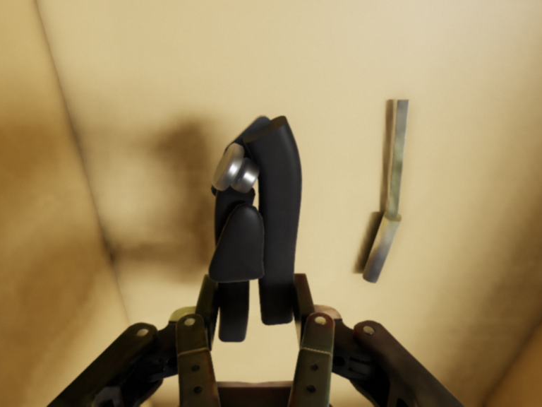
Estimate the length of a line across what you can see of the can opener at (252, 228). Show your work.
True size ≈ 3.8 cm
Endpoints: (214, 227), (297, 230)
Size in the image = √((297 − 214)² + (230 − 227)²) = 83 px
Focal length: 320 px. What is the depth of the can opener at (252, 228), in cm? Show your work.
Distance from the camera = focal length × true size / size in the image = 320 × 3.8 / 83 = 14.7 cm
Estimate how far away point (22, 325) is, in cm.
15.3
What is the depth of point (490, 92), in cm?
17.8
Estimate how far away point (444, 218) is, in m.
0.221
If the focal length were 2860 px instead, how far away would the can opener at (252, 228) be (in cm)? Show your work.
Distance from the camera = focal length × true size / size in the image = 2860 × 3.8 / 83 = 130.9 cm
